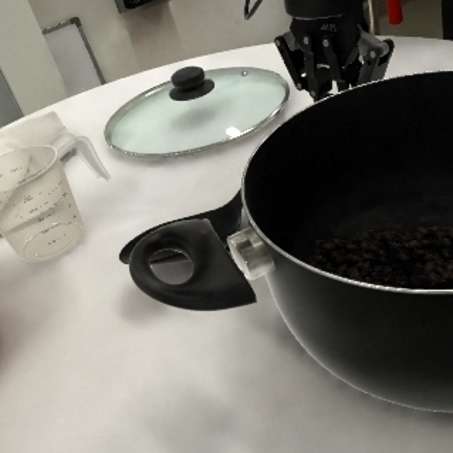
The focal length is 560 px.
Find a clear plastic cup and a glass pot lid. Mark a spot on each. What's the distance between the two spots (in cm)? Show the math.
Clear plastic cup: pixel (34, 202), depth ~ 48.4 cm
Glass pot lid: pixel (205, 110), depth ~ 67.2 cm
Difference in the image plane ~ 16.5 cm
Depth difference = 67.2 - 48.4 = 18.8 cm
Distance = sqrt(difference in the image plane**2 + depth difference**2) = sqrt(16.5**2 + 18.8**2) = 25.0 cm
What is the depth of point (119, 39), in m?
2.168
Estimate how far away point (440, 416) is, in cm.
31.4
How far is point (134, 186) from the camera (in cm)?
60.8
